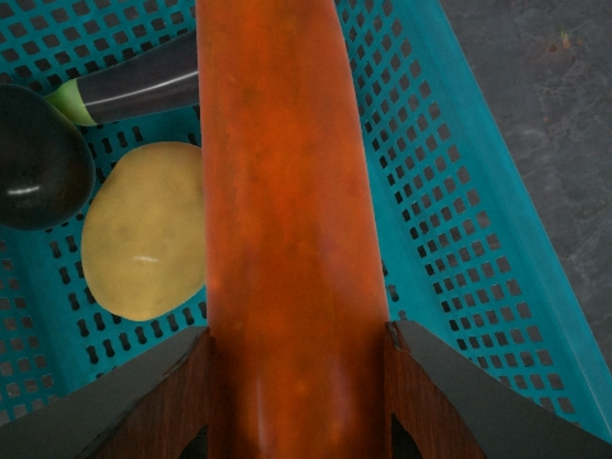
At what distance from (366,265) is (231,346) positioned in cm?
2.2

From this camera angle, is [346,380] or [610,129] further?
[610,129]

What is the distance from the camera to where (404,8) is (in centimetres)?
27.5

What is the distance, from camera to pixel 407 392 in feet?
0.239

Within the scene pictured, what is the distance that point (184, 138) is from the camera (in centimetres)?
36.2

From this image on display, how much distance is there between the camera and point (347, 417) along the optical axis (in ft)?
0.290

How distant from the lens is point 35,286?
34.5 centimetres

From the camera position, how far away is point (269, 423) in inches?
3.43

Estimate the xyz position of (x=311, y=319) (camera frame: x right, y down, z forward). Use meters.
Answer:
(0.001, 0.012, 0.085)

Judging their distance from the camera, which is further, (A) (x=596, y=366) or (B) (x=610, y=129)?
(B) (x=610, y=129)

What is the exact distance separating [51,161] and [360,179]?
255 mm

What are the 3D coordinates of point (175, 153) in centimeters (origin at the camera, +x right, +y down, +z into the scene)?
(-6.3, -3.7, 31.3)

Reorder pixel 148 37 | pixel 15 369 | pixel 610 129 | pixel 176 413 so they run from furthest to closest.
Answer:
pixel 610 129
pixel 148 37
pixel 15 369
pixel 176 413

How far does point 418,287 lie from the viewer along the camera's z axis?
350 mm

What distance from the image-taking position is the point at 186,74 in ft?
1.081

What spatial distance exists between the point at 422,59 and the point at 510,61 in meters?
0.129

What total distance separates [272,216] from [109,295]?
0.798 feet
